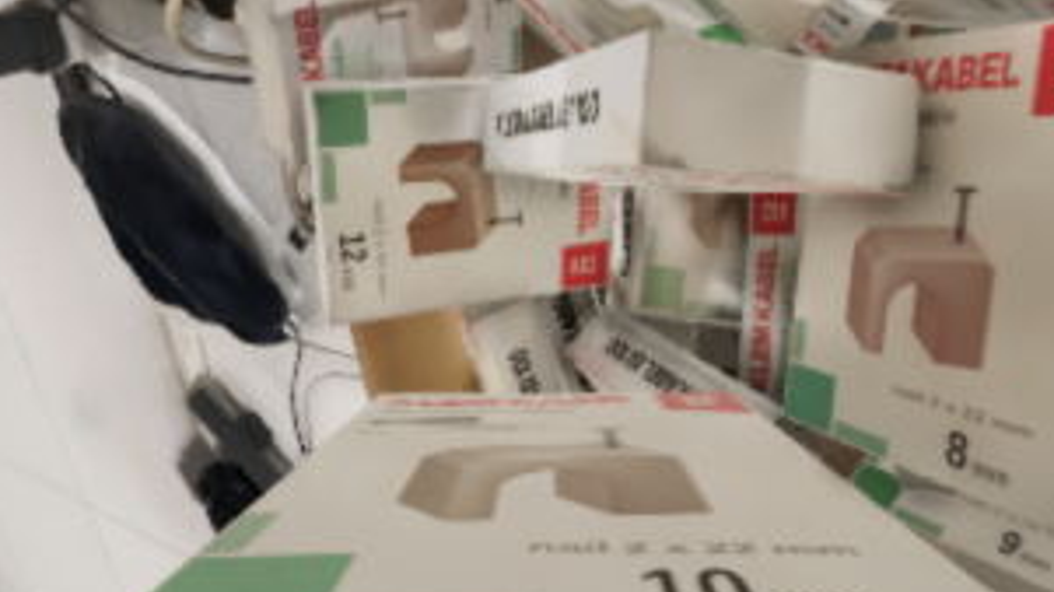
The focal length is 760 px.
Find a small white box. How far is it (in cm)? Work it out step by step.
Pixel: (1006, 345)
Edge pixels: (953, 489), (1018, 24)
Size in the image = √((1018 - 953)² + (489 - 24)²) = 470 px
Real size ≈ 9.0 cm
Distance = focal length × real size / size in the image = 760 × 9.0 / 470 = 14.6 cm
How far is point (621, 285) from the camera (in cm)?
24.4
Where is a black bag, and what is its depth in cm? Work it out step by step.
Pixel: (152, 204)
Edge pixels: (66, 97), (260, 346)
Size in the image = √((260 - 66)² + (346 - 97)²) = 316 px
Real size ≈ 23.6 cm
Distance = focal length × real size / size in the image = 760 × 23.6 / 316 = 56.8 cm
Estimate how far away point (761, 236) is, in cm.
22.9
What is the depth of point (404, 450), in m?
0.099
